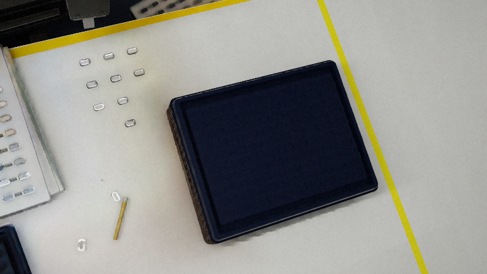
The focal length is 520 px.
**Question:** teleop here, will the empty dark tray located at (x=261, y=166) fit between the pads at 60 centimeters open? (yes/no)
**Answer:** Yes

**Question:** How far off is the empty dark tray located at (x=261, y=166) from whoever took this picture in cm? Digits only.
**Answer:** 72.0

